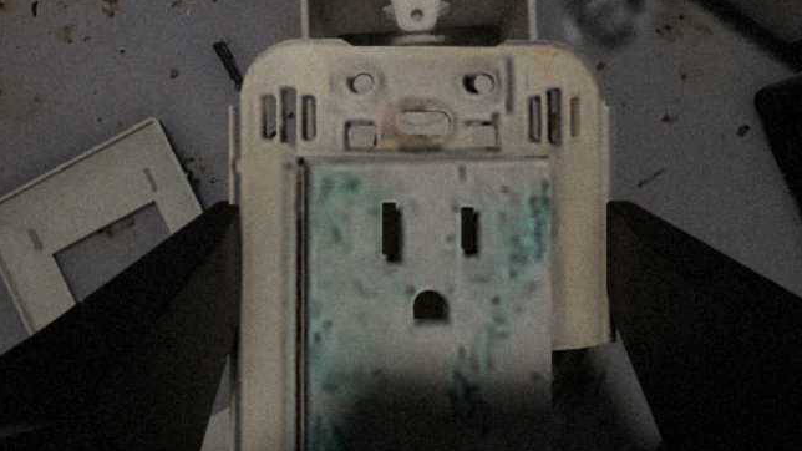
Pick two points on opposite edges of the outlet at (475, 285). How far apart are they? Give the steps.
Real size ≈ 6.2 cm
Opposite edges: (239, 285), (606, 285)
Size in the image = 606 − 239 = 367 px
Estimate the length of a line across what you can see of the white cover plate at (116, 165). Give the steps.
Real size ≈ 7.3 cm
Opposite edges: (1, 274), (191, 172)
Size in the image = √((191 − 1)² + (274 − 172)²) = 216 px
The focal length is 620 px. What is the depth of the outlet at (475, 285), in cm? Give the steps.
Depth = focal length × real size ÷ size in the image = 620 × 6.2 ÷ 367 = 10.5 cm
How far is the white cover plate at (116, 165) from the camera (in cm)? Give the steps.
Depth = focal length × real size ÷ size in the image = 620 × 7.3 ÷ 216 = 21.0 cm
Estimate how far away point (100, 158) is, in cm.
20.6
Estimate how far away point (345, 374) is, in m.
0.099
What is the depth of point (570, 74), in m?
0.105
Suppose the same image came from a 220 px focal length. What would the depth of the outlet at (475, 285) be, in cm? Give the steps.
Depth = focal length × real size ÷ size in the image = 220 × 6.2 ÷ 367 = 3.7 cm
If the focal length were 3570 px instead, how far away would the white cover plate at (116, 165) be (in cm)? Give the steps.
Depth = focal length × real size ÷ size in the image = 3570 × 7.3 ÷ 216 = 120.7 cm
